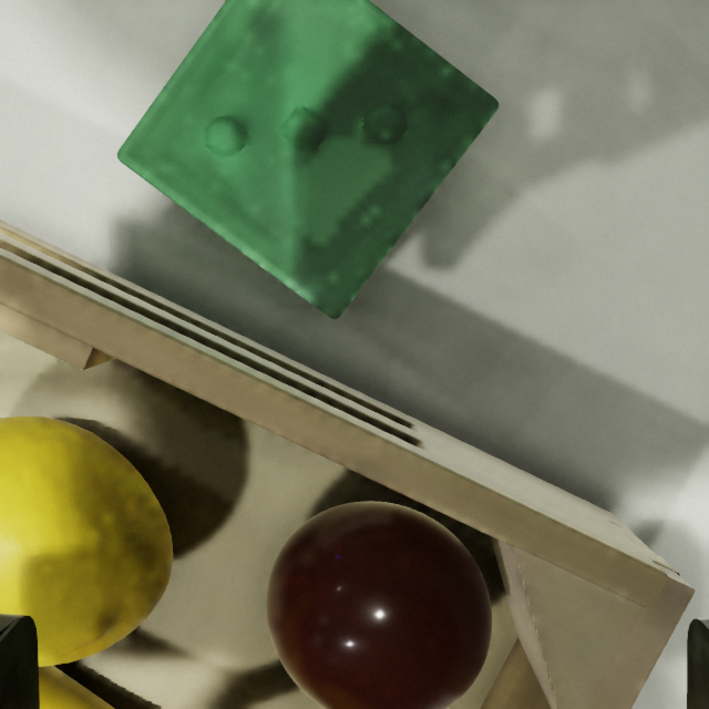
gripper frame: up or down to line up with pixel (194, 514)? Down
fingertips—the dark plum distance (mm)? Roughly 74 mm
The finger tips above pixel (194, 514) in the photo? No
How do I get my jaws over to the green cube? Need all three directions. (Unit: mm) Left by 13 mm, up by 79 mm, forward by 58 mm
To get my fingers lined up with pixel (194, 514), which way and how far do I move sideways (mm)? Left by 44 mm
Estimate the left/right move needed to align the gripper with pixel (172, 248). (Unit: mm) Left by 49 mm
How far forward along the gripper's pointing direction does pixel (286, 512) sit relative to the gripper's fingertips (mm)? Roughly 112 mm
